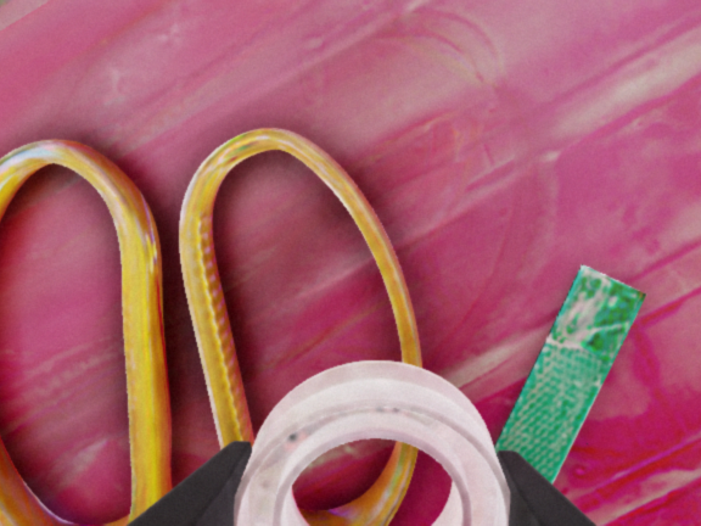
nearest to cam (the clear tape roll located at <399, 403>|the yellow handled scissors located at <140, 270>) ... The clear tape roll
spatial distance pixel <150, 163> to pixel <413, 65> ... 2.2 inches
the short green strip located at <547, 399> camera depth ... 6.1 inches
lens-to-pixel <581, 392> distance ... 6.1 inches
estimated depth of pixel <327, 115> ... 5.8 inches
